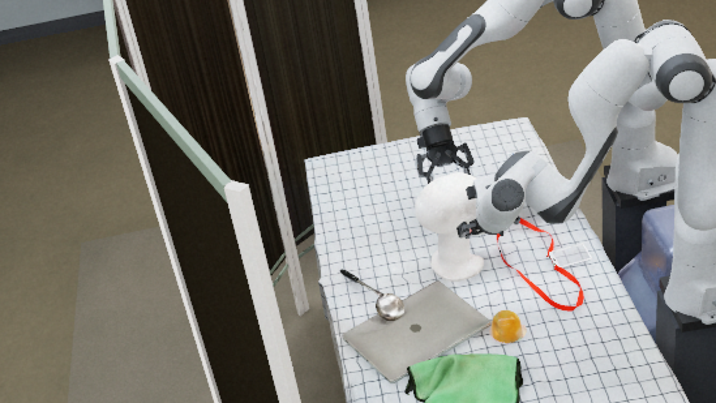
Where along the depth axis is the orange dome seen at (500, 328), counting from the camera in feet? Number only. 8.4
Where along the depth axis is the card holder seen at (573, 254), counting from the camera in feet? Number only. 9.1
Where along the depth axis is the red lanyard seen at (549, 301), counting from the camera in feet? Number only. 8.7
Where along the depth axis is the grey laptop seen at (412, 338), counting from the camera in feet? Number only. 8.6
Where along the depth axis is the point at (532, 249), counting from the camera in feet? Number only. 9.3
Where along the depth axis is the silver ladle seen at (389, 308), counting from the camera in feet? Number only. 8.8
